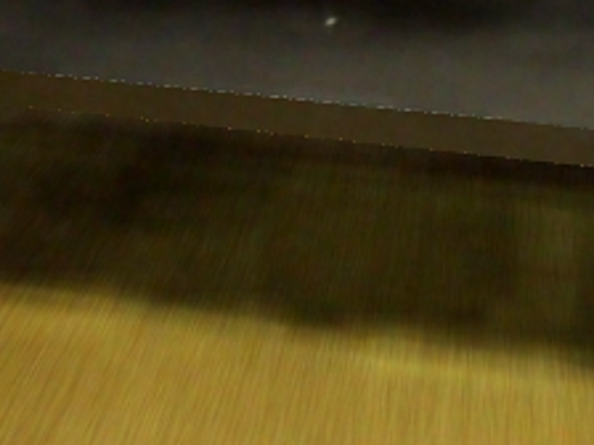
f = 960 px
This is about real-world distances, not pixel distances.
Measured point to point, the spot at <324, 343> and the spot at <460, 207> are 0.121 m apart.
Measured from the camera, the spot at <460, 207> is 0.509 m away.
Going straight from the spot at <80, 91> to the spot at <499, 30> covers 0.167 m.
